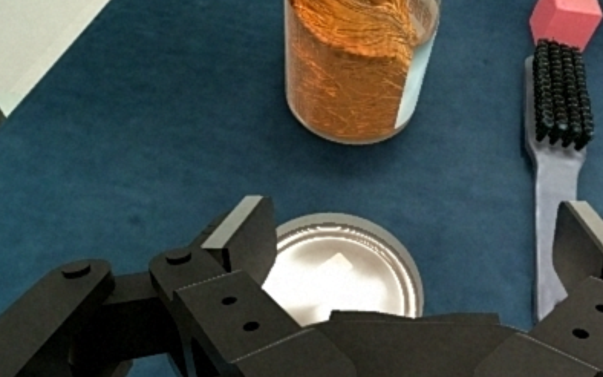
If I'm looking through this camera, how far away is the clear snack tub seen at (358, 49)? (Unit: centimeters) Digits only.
23.0
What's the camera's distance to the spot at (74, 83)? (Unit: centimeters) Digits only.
31.1
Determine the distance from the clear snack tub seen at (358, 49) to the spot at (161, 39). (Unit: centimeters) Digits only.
15.7
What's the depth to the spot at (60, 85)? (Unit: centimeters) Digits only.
31.0
